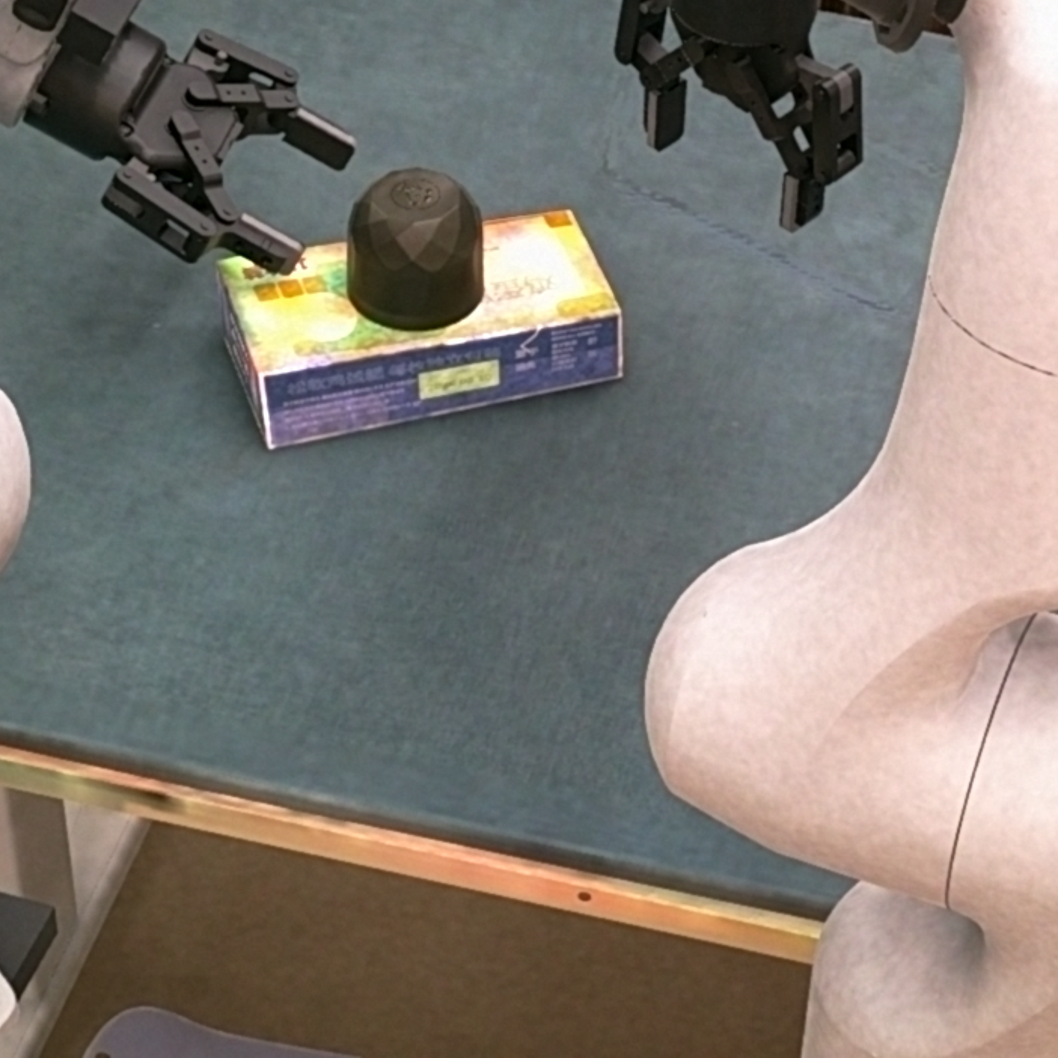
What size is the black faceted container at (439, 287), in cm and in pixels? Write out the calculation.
Physical span ≈ 8.8 cm
Edges: (415, 167), (415, 331)
Span in pixels = 331 - 167 = 164 px
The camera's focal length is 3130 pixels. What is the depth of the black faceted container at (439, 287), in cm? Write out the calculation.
Depth = focal length · physical span / span in pixels = 3130 · 8.8 / 164 = 168.0 cm
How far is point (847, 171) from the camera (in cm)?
155.9
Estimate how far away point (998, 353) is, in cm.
97.1
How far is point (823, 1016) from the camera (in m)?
1.178
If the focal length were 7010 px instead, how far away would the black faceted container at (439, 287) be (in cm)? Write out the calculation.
Depth = focal length · physical span / span in pixels = 7010 · 8.8 / 164 = 376.1 cm
